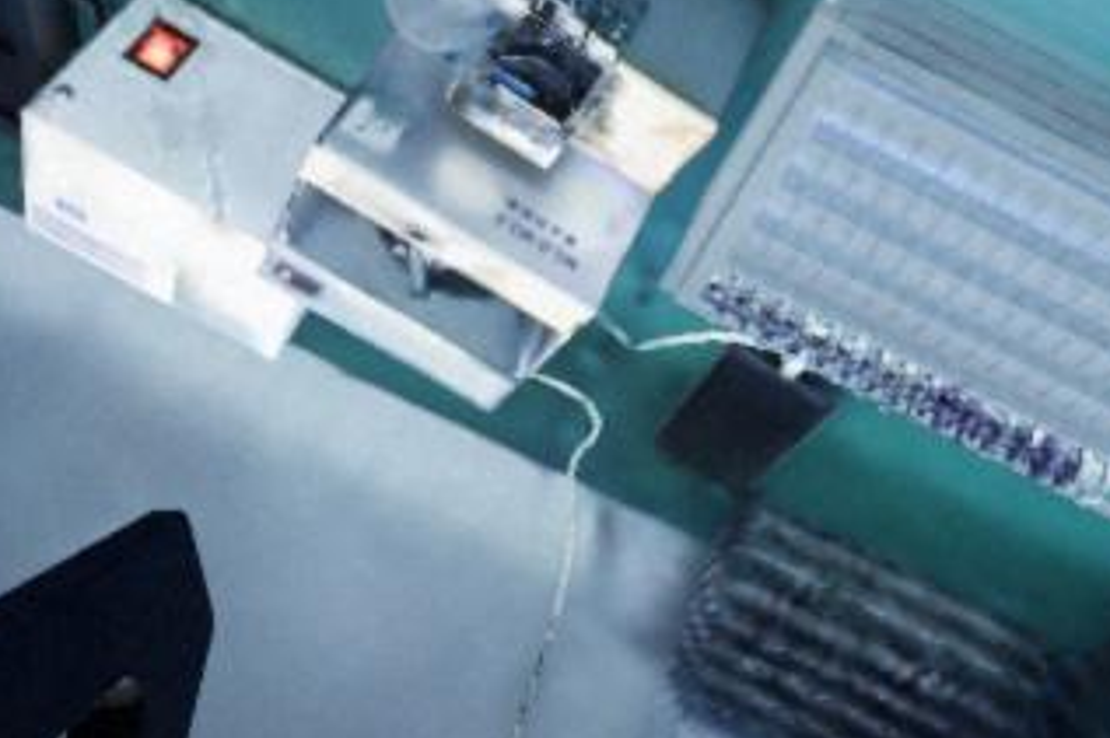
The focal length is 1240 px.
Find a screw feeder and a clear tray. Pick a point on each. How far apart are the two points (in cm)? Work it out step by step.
Screw feeder: pixel (586, 57), depth ≈ 46.4 cm
Clear tray: pixel (1066, 292), depth ≈ 53.3 cm
Difference across the image ≈ 22.0 cm
Depth difference = 53.3 - 46.4 = 6.9 cm
Total distance = √(difference across the image² + depth difference²) = √(22.0² + 6.9²) = 23.1 cm
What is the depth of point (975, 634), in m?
0.874
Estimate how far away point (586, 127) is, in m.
0.499
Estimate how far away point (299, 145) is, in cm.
64.3
